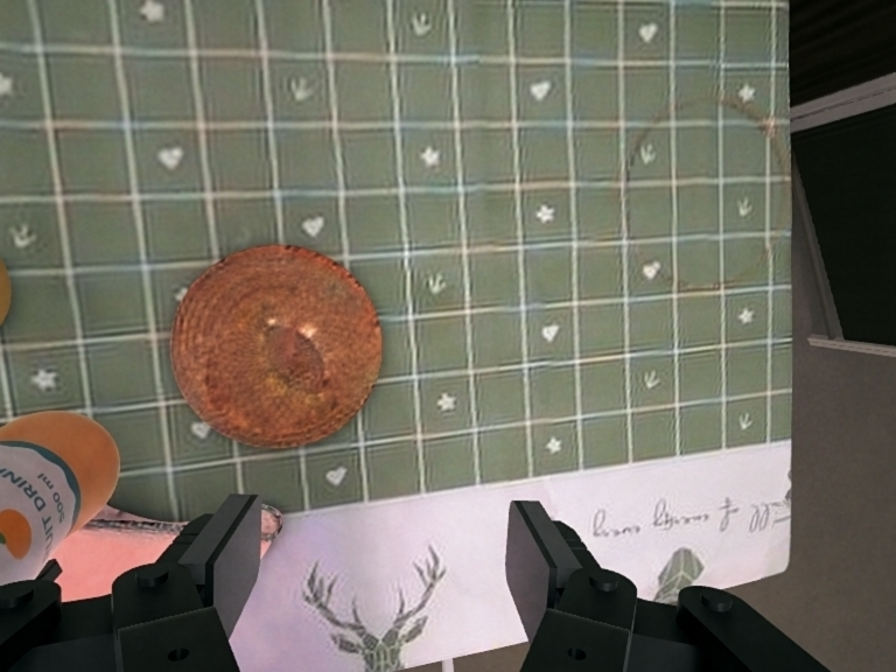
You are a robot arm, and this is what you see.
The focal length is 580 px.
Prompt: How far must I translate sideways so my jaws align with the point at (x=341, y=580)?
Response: left by 0.044 m

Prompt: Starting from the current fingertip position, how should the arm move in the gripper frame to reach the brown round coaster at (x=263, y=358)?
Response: left by 0.097 m, then up by 0.000 m, then forward by 0.305 m

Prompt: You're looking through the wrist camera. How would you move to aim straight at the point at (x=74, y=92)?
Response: left by 0.214 m, then up by 0.186 m

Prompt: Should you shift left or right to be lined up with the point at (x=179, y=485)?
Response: left

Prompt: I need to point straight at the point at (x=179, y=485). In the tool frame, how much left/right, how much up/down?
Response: left by 0.161 m, then down by 0.095 m

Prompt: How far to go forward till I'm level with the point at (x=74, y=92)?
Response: about 0.294 m

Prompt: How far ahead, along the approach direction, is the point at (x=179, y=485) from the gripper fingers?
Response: about 0.300 m

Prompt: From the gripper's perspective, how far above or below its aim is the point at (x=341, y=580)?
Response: down by 0.186 m

